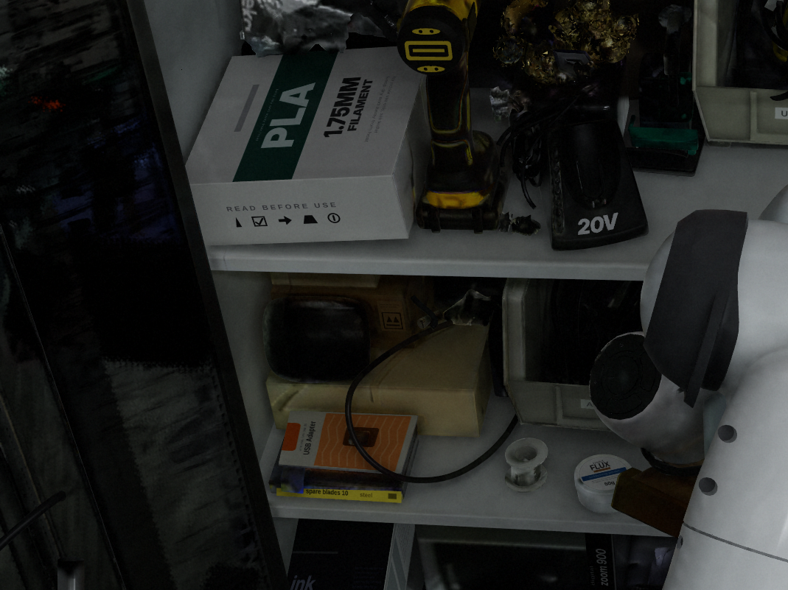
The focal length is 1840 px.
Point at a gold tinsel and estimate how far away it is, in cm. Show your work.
Location: (529, 24)
Edge pixels: (496, 47), (626, 62)
Size in pixels = √((626 − 496)² + (62 − 47)²) = 131 px
Actual size ≈ 11.5 cm
Depth = focal length × actual size ÷ size in pixels = 1840 × 11.5 ÷ 131 = 161.5 cm
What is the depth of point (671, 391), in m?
1.414
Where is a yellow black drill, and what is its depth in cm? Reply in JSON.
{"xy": [448, 5], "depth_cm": 147.3}
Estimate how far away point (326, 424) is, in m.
1.871
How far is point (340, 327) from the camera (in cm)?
184.9
